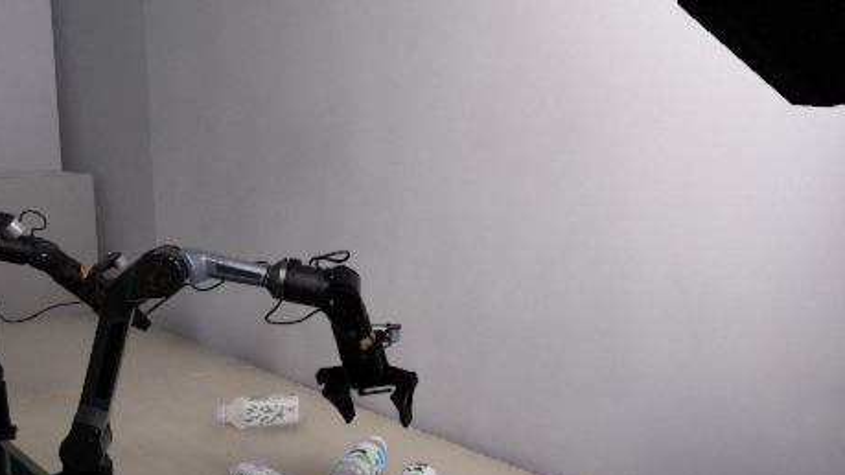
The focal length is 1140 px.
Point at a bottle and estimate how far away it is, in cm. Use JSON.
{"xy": [363, 455], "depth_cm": 190.7}
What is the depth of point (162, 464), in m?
2.076
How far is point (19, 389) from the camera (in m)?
2.669
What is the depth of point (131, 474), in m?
2.025
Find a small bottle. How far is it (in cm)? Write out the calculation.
Position in the image: (260, 407)
Endpoints: (223, 414), (305, 409)
Apparent size = √((305 - 223)² + (414 - 409)²) = 82 px
Real size ≈ 16.6 cm
Depth = focal length × real size / apparent size = 1140 × 16.6 / 82 = 230.8 cm
